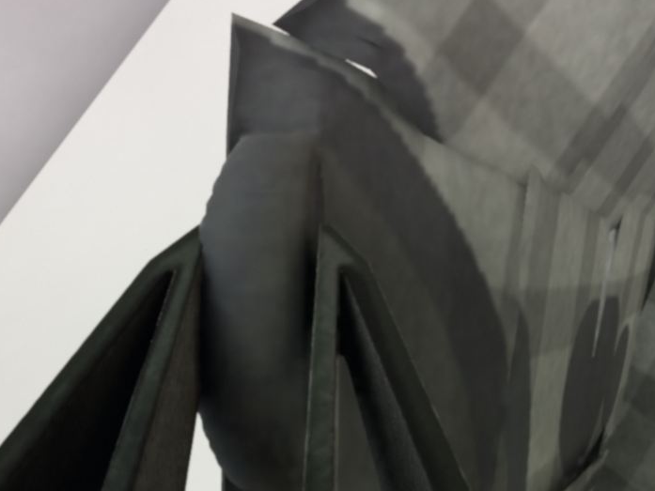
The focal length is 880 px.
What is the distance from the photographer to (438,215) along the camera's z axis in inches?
5.78

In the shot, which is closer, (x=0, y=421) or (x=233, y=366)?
(x=233, y=366)

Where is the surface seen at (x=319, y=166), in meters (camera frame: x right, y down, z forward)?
(-0.001, -0.010, 0.112)

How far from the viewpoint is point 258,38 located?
0.407 ft

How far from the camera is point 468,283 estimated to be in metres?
0.15

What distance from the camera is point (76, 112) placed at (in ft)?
2.11

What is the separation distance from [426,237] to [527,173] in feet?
0.10

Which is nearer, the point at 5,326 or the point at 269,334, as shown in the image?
the point at 269,334

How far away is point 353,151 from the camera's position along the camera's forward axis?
123 mm

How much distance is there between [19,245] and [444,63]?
601mm

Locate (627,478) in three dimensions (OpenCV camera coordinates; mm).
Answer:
(119, 92, 349)

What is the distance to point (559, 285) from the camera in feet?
0.61

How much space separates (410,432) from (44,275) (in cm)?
62.1

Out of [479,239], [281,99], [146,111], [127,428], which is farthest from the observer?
[146,111]

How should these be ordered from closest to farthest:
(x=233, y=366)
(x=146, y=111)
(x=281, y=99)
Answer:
(x=233, y=366)
(x=281, y=99)
(x=146, y=111)

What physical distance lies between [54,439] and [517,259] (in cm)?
10.7

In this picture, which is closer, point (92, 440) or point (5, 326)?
point (92, 440)

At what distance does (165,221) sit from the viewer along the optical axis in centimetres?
56.9

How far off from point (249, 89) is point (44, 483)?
0.204ft

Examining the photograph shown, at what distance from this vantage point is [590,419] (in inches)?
9.43

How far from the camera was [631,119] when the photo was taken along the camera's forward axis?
0.610 ft

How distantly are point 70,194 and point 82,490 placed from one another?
1.933 feet

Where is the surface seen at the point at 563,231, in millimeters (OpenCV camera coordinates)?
(50, -3, 184)
